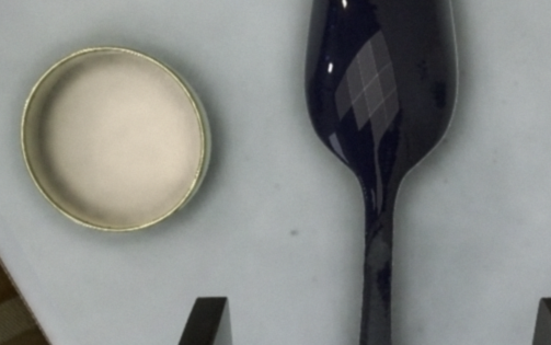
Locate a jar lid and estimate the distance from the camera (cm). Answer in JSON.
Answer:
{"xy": [92, 119], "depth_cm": 21.9}

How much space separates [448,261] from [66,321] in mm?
151

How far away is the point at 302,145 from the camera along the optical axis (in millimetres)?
212

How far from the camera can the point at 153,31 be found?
21.5 cm

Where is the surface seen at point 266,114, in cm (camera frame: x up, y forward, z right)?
(2.1, 21.3, -0.2)

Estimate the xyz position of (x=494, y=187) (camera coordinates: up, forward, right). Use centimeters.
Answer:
(-0.6, 20.5, 8.2)

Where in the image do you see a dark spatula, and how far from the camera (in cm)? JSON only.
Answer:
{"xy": [368, 116], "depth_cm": 18.3}

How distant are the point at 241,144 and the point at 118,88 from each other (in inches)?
1.91

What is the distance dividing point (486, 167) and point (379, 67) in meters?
0.060

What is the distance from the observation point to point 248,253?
21.9cm

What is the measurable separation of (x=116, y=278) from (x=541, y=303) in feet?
0.524

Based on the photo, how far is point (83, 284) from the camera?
0.748ft

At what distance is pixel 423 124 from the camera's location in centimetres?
18.4

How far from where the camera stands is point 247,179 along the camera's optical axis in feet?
0.709

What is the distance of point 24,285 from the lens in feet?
0.761

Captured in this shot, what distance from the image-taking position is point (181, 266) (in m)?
0.223
